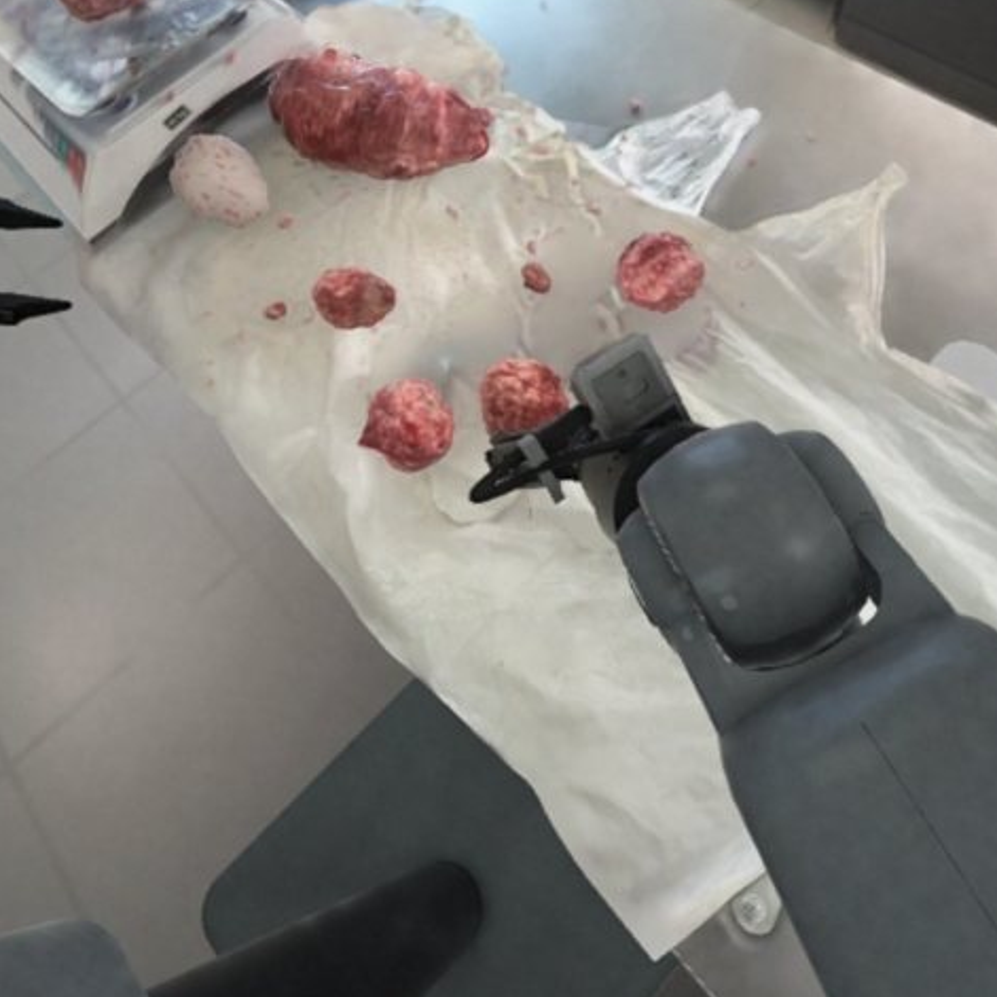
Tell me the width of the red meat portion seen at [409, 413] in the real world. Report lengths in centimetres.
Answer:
7.6 cm
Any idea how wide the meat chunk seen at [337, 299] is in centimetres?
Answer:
8.0 cm
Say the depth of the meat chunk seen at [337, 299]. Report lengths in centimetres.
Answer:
66.3 cm
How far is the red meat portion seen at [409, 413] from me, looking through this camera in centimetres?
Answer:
58.1 cm
